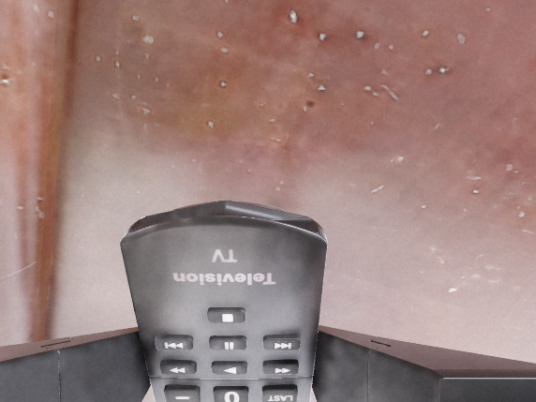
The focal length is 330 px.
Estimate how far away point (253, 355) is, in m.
0.09
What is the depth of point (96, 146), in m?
0.13
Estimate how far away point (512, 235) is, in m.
0.15
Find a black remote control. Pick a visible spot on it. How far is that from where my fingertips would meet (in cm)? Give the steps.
Where the fingertips would meet: at (239, 335), depth ~ 11.4 cm
Black remote control: at (225, 345), depth ~ 8.8 cm
Forward = object depth - fingertip depth = 8.8 - 11.4 = -2.6 cm
Right of the fingertips ~ -0.2 cm
Down from the fingertips ~ -0.8 cm
Straight-line distance = sqrt(forward**2 + right**2 + down**2) = sqrt((-2.6)**2 + (-0.2)**2 + (-0.8)**2) = 2.7 cm
